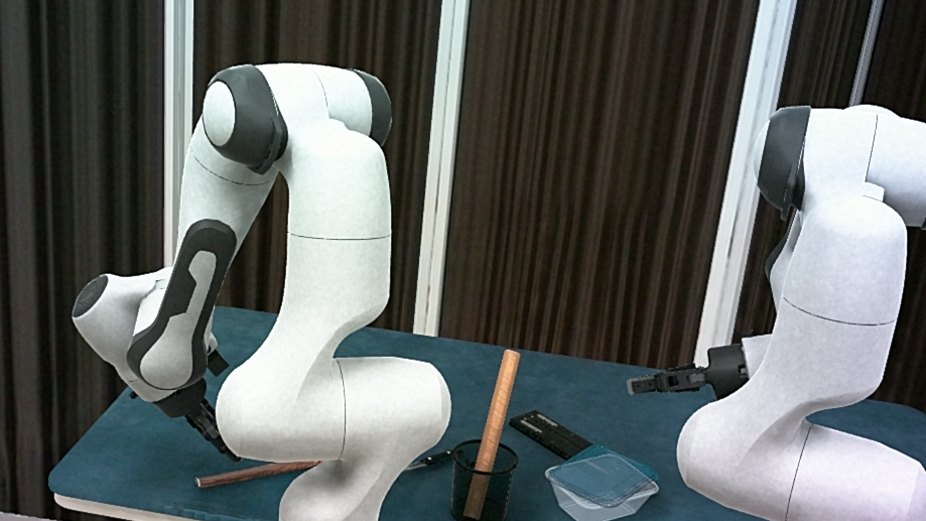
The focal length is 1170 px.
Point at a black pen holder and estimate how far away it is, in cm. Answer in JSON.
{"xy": [479, 501], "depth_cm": 166.6}
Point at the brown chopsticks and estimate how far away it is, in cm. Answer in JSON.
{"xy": [201, 481], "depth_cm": 172.7}
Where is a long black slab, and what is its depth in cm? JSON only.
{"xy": [540, 422], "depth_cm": 197.1}
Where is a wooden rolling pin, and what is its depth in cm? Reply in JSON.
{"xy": [491, 431], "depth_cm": 170.6}
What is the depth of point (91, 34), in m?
2.226
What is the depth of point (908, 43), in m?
2.039
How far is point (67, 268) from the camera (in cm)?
240.6
